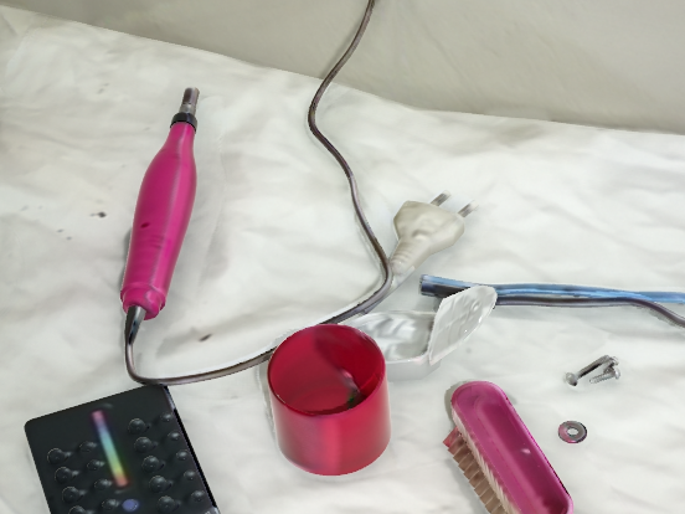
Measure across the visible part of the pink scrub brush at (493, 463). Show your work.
Actual size ~ 3.7 cm
Edges: (469, 480), (533, 438)
Size in the image = sqrt((533 - 469)**2 + (480 - 438)**2) = 77 px
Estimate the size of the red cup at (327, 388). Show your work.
Actual size ~ 7.0 cm
Edges: (321, 324), (337, 475)
Size in the image = sqrt((337 - 321)**2 + (475 - 324)**2) = 152 px
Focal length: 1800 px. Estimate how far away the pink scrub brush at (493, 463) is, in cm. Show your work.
Depth = focal length * actual size / size in the image = 1800 * 3.7 / 77 = 86.5 cm
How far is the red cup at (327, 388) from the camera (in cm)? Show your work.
Depth = focal length * actual size / size in the image = 1800 * 7.0 / 152 = 82.9 cm
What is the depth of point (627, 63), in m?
0.976
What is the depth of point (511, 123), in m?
1.006
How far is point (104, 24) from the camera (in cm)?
115.2
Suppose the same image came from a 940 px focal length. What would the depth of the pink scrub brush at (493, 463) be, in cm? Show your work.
Depth = focal length * actual size / size in the image = 940 * 3.7 / 77 = 45.2 cm
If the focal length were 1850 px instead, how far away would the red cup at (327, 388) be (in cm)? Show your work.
Depth = focal length * actual size / size in the image = 1850 * 7.0 / 152 = 85.2 cm
